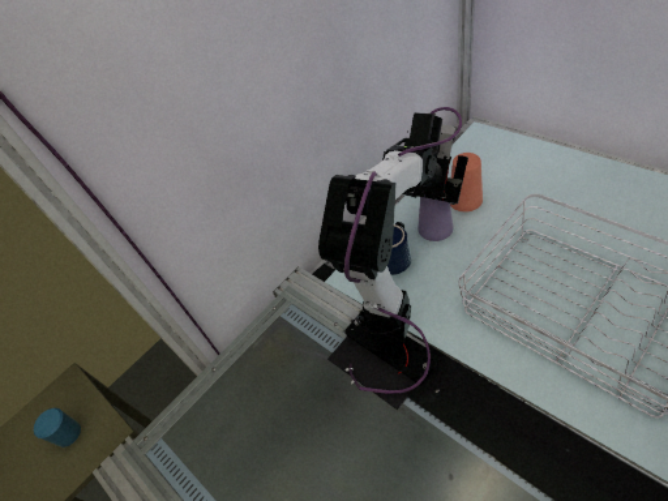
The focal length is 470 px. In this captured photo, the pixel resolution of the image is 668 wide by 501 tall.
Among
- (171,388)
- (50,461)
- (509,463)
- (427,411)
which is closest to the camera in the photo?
(509,463)

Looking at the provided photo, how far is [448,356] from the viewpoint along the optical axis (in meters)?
0.936

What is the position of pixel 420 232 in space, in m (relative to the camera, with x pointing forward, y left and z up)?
(1.145, -0.214, 0.043)

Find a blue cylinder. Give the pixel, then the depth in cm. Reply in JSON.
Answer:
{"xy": [45, 427], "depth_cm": 103.1}

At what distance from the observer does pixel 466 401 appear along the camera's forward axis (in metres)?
0.873

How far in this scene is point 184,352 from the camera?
981 mm

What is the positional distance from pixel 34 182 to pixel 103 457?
704 millimetres

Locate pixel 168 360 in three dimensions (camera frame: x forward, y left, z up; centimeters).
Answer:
(196.7, 69.8, -46.6)

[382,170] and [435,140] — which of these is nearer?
[382,170]

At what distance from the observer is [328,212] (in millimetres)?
657

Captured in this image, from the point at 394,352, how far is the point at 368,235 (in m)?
0.376

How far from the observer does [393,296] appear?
2.694 ft

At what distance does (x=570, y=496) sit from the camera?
0.743m

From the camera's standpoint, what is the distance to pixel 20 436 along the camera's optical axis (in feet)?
3.678

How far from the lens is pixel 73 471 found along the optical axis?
40.91 inches

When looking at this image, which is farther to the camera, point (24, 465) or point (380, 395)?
point (24, 465)

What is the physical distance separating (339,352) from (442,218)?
39.2 centimetres

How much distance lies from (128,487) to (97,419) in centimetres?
28.6
